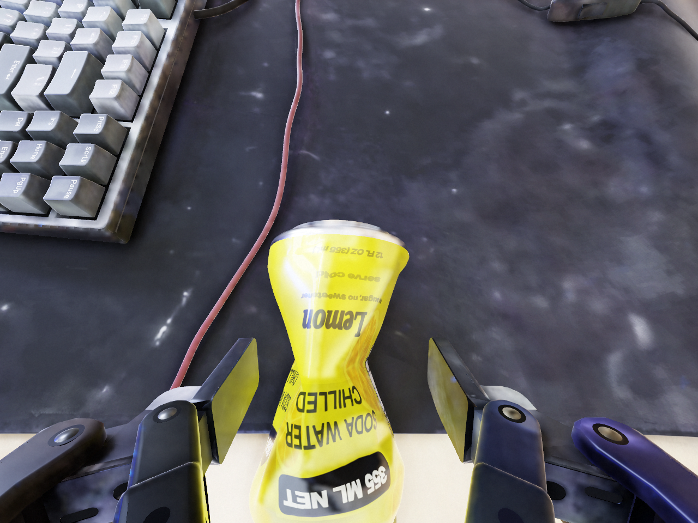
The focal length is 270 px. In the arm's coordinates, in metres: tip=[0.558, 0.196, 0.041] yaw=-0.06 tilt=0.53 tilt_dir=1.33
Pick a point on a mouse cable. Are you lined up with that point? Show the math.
Mouse cable: at (292, 112)
Where the gripper would land: (337, 348)
Gap right in the image ≈ -0.034 m
Gap up in the image ≈ 0.154 m
Image right, in the arm's axes = (cos(yaw), sin(yaw)) = (cos(-0.06), sin(-0.06)) = (0.998, -0.060)
Image up, in the arm's axes = (-sin(yaw), cos(yaw)) = (0.060, 0.998)
Move = gap right * image right + gap up * image up = -0.034 * (0.998, -0.060) + 0.154 * (0.060, 0.998) = (-0.025, 0.156) m
Target = tip + move = (0.558, 0.196) + (-0.025, 0.156) = (0.533, 0.352) m
Length of the move = sqrt((-0.025)^2 + 0.156^2) = 0.158 m
Lined up (within 0.02 m)? 0.158 >= 0.02, so no
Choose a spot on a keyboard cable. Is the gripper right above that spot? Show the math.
Keyboard cable: at (215, 12)
Where the gripper would land: (337, 348)
Gap right in the image ≈ -0.098 m
Gap up in the image ≈ 0.244 m
Image right, in the arm's axes = (cos(yaw), sin(yaw)) = (cos(-0.06), sin(-0.06)) = (0.998, -0.060)
Image up, in the arm's axes = (-sin(yaw), cos(yaw)) = (0.060, 0.998)
Move = gap right * image right + gap up * image up = -0.098 * (0.998, -0.060) + 0.244 * (0.060, 0.998) = (-0.083, 0.249) m
Target = tip + move = (0.558, 0.196) + (-0.083, 0.249) = (0.475, 0.445) m
Length of the move = sqrt((-0.083)^2 + 0.249^2) = 0.262 m
Lined up (within 0.02 m)? 0.262 >= 0.02, so no
